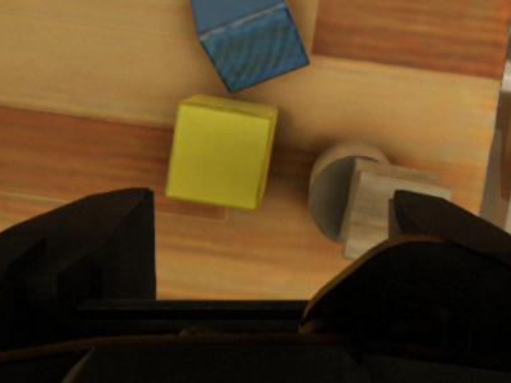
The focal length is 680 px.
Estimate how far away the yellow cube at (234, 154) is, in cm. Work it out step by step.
Physical size ≈ 3.0 cm
Edges: (171, 143), (269, 160)
Apparent size = √((269 − 171)² + (160 − 143)²) = 99 px
Distance from the camera = focal length × physical size ÷ apparent size = 680 × 3.0 ÷ 99 = 20.6 cm
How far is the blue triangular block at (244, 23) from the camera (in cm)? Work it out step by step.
Physical size ≈ 2.9 cm
Edges: (199, 41), (288, 7)
Apparent size = √((288 − 199)² + (41 − 7)²) = 95 px
Distance from the camera = focal length × physical size ÷ apparent size = 680 × 2.9 ÷ 95 = 20.8 cm
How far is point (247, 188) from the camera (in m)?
0.205
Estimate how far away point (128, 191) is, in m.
0.128
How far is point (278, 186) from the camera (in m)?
0.235
